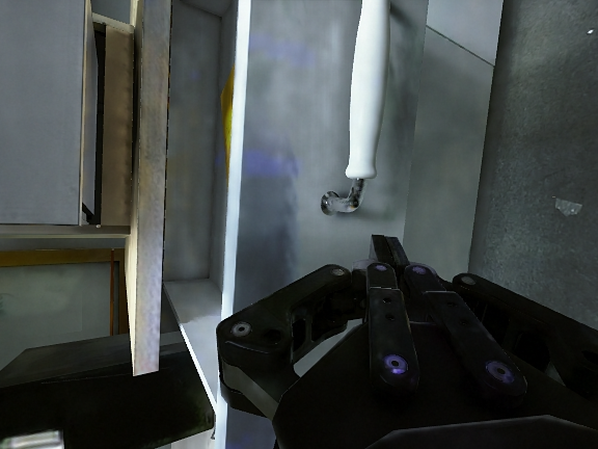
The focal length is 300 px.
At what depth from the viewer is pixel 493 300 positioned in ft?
0.353

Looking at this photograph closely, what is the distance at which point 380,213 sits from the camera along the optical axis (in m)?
0.205

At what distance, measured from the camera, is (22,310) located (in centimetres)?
110.9

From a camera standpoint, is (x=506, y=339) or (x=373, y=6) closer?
(x=506, y=339)

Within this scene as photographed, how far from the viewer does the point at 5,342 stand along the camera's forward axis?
109.6 cm

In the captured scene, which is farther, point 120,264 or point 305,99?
point 120,264

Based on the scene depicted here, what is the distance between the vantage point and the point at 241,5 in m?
0.158

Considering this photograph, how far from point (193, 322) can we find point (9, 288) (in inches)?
40.82

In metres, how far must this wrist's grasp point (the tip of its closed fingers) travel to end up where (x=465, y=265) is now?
0.743

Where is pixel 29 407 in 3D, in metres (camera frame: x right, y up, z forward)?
(-0.497, -0.341, 0.610)

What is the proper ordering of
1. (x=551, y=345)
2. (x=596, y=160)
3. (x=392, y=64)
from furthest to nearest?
1. (x=596, y=160)
2. (x=392, y=64)
3. (x=551, y=345)

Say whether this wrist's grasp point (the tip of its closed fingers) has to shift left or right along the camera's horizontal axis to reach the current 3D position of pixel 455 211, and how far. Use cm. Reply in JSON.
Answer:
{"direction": "right", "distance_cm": 34.7}

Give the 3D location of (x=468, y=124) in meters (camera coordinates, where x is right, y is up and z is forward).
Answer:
(0.422, 0.248, 0.721)

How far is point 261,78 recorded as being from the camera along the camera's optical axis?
0.506ft

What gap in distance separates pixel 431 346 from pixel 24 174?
0.293 metres

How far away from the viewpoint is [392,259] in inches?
5.66

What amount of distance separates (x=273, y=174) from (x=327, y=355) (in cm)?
10.3

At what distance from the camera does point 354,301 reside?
12.6cm

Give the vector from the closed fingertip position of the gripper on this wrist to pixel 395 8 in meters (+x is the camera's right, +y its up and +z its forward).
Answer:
(0.013, 0.154, 0.018)

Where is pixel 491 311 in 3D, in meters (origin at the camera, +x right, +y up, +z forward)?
(0.077, -0.034, 0.115)

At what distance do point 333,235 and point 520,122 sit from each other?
0.879 metres

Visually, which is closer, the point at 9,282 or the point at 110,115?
the point at 110,115

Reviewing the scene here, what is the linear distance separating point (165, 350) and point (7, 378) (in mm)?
278

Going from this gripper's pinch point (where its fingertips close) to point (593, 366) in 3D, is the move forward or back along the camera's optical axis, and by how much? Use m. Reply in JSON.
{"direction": "back", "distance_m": 0.095}

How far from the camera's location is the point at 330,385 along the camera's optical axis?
7.6cm

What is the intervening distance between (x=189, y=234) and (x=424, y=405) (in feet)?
1.991

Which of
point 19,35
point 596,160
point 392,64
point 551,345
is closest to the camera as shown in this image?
point 551,345
